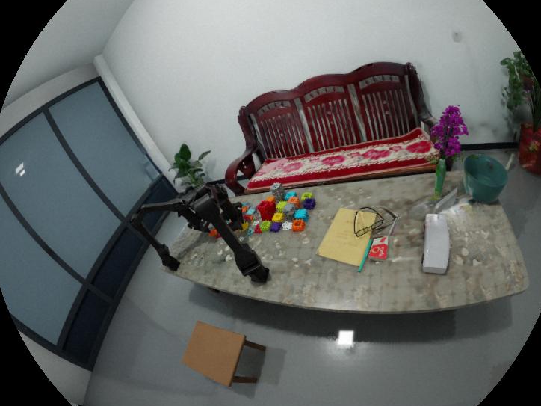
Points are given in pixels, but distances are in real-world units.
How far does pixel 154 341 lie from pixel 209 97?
2408 mm

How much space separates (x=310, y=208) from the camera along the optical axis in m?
0.963

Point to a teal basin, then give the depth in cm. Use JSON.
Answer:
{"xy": [481, 179], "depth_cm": 55.9}

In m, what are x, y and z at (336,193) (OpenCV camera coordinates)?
(0.336, -0.049, 0.972)

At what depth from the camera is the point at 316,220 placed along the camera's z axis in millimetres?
899

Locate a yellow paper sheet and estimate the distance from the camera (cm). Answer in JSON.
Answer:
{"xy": [343, 250], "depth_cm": 71.6}

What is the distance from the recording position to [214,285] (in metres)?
0.861

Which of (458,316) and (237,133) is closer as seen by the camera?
(458,316)

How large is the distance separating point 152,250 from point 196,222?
1.784 m

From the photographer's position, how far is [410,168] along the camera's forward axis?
102.6 cm

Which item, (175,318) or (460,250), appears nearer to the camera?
(460,250)

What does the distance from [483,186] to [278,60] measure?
1659 mm

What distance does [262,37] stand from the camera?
1.251m

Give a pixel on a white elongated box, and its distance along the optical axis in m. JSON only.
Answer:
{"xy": [439, 243], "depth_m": 0.475}

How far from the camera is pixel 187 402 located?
0.747 m

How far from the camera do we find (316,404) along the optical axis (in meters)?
0.592

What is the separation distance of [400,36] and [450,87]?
594mm

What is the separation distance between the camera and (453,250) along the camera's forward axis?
479 mm

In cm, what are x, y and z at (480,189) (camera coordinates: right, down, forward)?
(84.1, -5.0, 47.6)

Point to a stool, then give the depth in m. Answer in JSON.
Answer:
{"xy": [209, 351], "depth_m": 0.771}
